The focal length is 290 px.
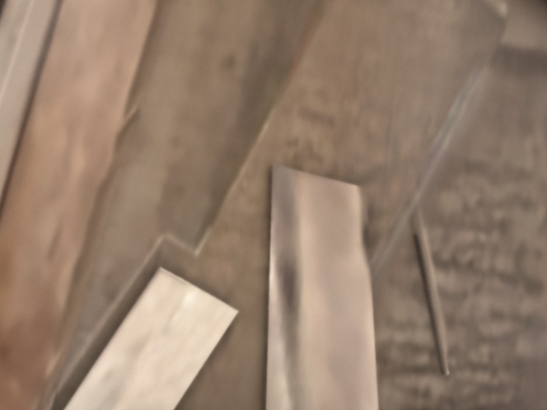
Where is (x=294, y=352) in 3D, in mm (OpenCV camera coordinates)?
(17, 87, 176)

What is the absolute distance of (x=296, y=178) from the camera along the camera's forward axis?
181mm

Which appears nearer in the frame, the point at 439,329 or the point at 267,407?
the point at 439,329

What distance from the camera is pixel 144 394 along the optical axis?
0.187m

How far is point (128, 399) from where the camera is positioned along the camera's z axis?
188mm

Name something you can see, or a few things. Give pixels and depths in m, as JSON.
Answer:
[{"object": "white wood strip", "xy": [183, 321], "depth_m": 0.187}]

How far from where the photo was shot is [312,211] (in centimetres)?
17.8

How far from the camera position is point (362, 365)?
0.168m

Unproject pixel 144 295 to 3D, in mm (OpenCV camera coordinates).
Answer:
(-71, 52, 189)

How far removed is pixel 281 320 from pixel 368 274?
60 mm

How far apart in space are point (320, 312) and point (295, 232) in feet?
0.164

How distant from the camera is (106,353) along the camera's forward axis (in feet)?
0.624

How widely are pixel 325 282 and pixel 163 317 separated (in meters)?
0.098

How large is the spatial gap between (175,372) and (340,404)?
9.9 cm

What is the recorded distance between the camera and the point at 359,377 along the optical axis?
168mm

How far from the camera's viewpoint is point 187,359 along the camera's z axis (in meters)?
0.186
